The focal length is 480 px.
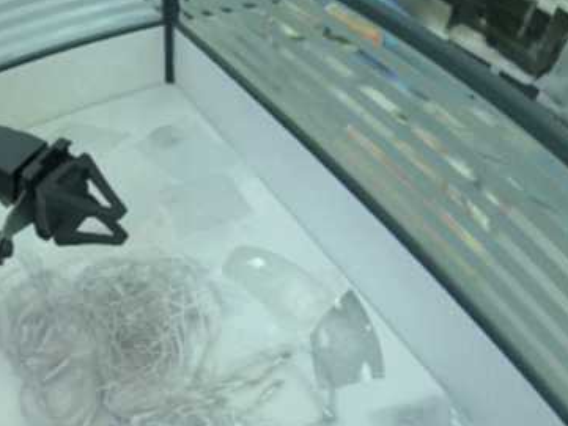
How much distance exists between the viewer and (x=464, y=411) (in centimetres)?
51.0

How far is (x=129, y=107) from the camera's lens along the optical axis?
84.8 cm

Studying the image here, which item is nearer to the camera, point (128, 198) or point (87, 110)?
point (128, 198)

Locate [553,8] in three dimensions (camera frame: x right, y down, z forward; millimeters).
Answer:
(1021, -819, 1549)

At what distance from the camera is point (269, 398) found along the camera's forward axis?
50.5 centimetres

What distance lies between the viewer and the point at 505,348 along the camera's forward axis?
0.42 metres

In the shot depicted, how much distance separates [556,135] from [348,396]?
1.184 ft

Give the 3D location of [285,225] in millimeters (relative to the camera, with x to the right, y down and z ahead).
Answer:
(2, 18, 687)

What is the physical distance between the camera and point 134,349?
0.51 m

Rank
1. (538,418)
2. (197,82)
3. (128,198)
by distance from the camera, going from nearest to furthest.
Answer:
(538,418) < (128,198) < (197,82)

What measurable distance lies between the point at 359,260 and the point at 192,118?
421mm

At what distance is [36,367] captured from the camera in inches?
19.22

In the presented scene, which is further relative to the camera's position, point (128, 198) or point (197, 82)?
point (197, 82)

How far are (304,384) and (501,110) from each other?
0.36 meters

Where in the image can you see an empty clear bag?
[221, 208]

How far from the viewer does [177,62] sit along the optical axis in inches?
34.14

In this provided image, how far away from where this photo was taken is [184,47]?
32.10 inches

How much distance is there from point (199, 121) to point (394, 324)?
0.49 meters
